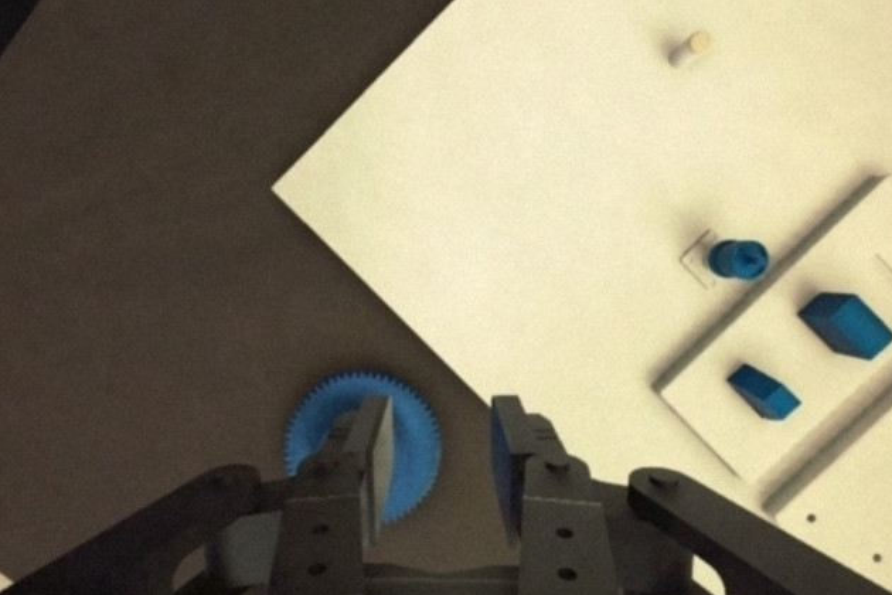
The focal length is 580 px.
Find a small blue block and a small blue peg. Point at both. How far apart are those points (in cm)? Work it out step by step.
Small blue block: pixel (746, 380), depth ~ 21.1 cm
Small blue peg: pixel (749, 267), depth ~ 19.9 cm
Difference across the image ~ 4.1 cm
Depth difference = 21.1 - 19.9 = 1.2 cm
Distance = sqrt(difference across the image**2 + depth difference**2) = sqrt(4.1**2 + 1.2**2) = 4.3 cm
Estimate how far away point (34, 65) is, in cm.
23.0
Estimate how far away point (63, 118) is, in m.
0.231
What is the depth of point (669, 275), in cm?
22.5
